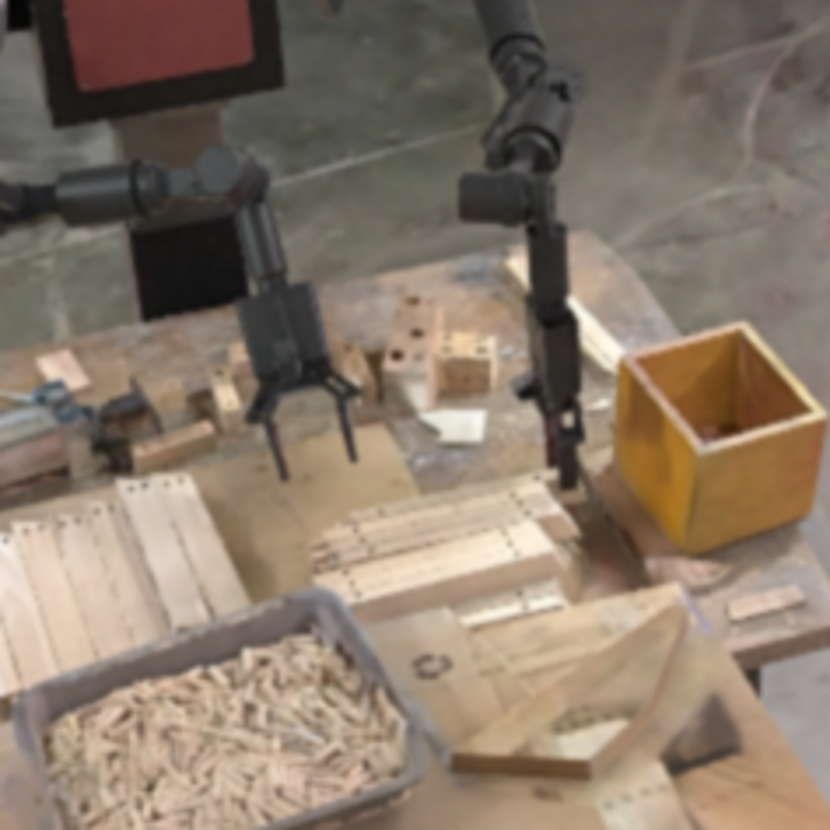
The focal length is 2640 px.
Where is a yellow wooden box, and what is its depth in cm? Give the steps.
Position in the image: (775, 485)
Endpoints: (685, 336), (751, 535)
Size in the image = √((751 - 685)² + (535 - 336)²) = 210 px
Physical size ≈ 25.6 cm
Depth = focal length · physical size / size in the image = 2640 · 25.6 / 210 = 321.8 cm
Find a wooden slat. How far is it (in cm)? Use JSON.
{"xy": [120, 541], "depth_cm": 318.1}
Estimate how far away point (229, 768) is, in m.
2.778
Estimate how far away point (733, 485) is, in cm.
311.1
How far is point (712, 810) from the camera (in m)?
2.748
